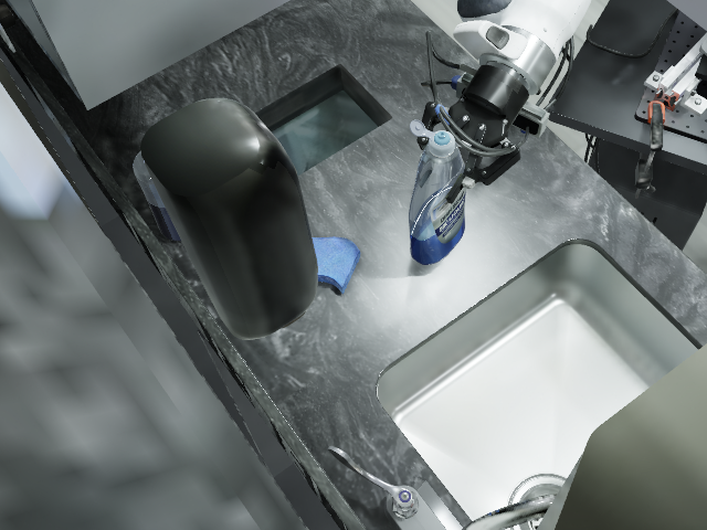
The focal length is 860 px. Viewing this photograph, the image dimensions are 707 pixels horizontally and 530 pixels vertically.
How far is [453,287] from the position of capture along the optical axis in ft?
3.966

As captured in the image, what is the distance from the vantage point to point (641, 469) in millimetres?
384

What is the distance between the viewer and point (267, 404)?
1.033 meters

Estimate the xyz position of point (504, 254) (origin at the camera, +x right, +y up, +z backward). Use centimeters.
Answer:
(21.6, 1.5, -123.0)

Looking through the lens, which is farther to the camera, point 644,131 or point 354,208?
point 644,131

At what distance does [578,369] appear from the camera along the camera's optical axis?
50.86 inches

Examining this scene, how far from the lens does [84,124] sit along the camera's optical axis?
1.389m

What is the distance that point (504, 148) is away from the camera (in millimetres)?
1058

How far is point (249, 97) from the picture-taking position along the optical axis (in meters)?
1.397

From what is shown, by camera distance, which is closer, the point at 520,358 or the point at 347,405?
the point at 347,405

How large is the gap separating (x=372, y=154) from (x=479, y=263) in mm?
249

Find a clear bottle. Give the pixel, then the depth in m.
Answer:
[430, 193], 1.058 m

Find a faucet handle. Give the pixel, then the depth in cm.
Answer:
(404, 495), 100.6 cm

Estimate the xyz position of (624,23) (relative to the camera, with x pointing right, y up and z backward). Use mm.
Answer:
(503, 447, -1587)

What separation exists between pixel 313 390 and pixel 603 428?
77.5 cm

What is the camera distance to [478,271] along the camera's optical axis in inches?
48.00

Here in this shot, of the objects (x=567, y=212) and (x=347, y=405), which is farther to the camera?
(x=567, y=212)

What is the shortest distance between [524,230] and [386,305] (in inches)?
9.21

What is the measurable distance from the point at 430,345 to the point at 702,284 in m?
0.387
